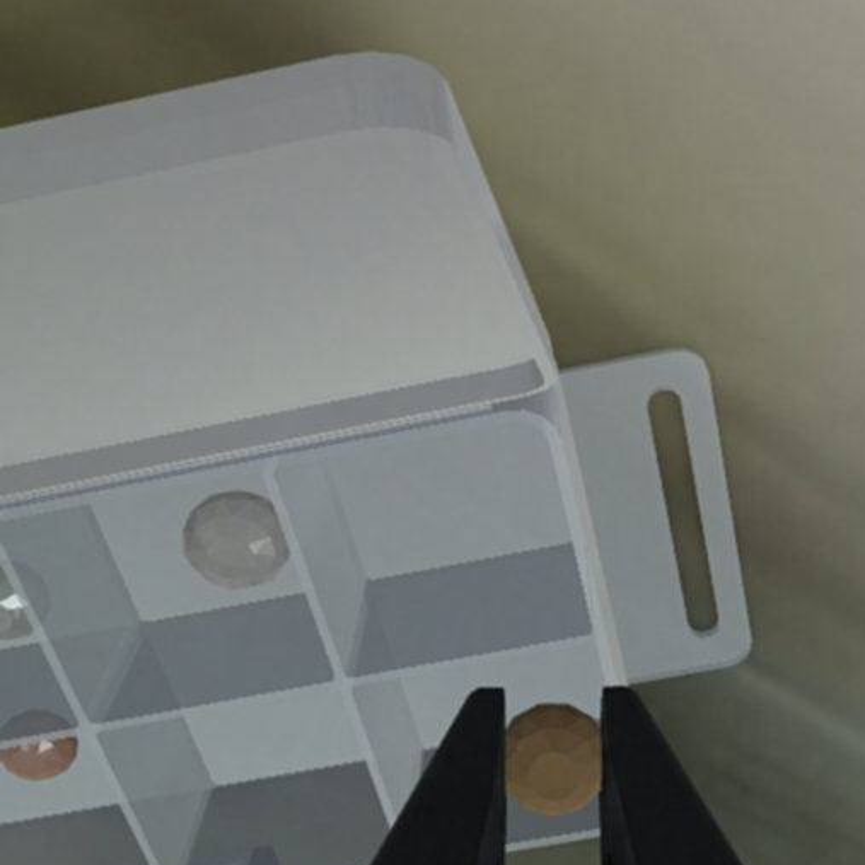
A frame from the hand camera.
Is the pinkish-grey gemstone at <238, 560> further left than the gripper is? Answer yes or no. yes
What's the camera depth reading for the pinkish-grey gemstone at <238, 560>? about 139 mm
